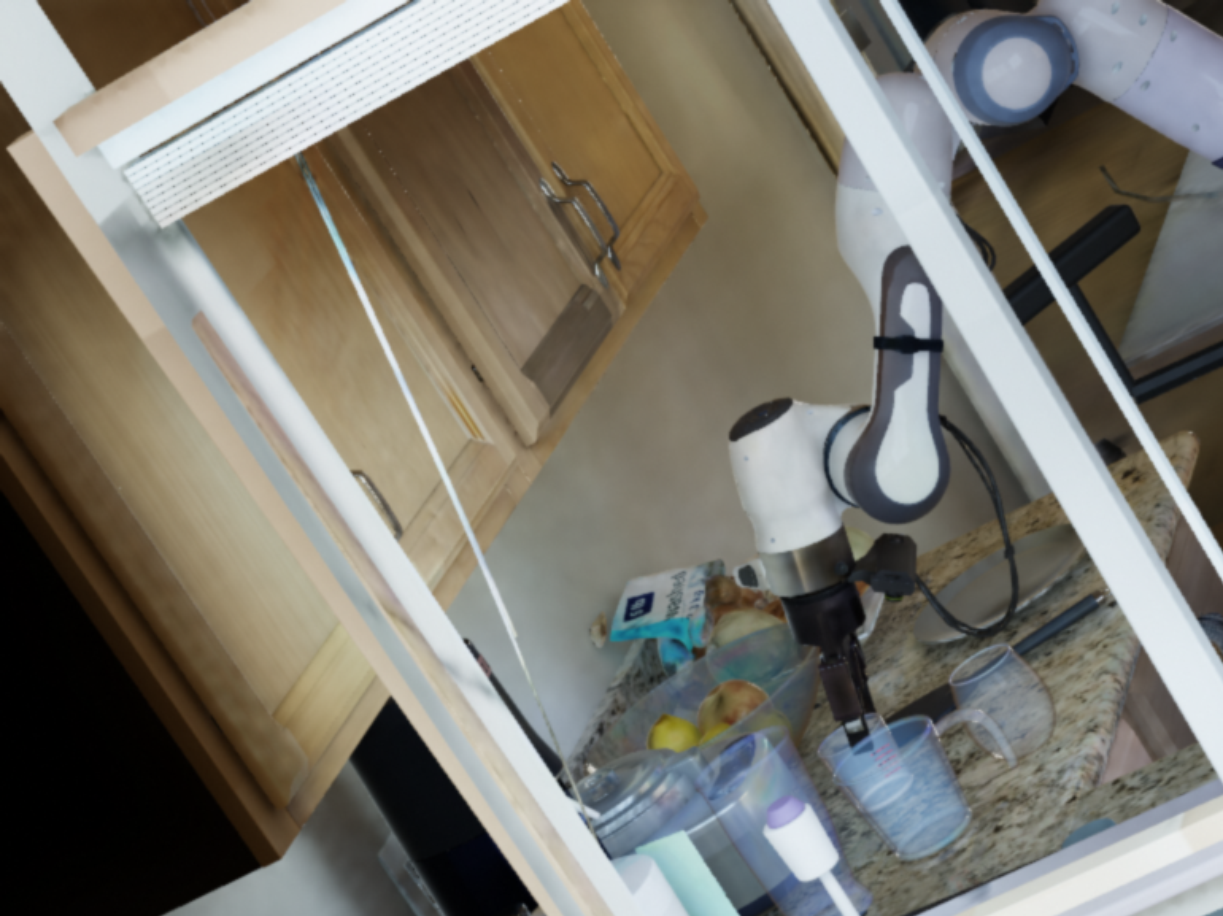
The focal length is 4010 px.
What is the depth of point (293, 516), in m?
2.921
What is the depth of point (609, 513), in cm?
468.9
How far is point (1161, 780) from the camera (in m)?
3.626
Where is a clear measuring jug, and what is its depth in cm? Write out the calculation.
Location: (928, 815)
Edge pixels: (889, 723), (971, 819)
Size in pixels = √((971 − 889)² + (819 − 723)²) = 126 px
Physical size ≈ 12.4 cm
Depth = focal length × physical size ÷ size in pixels = 4010 × 12.4 ÷ 126 = 394.6 cm
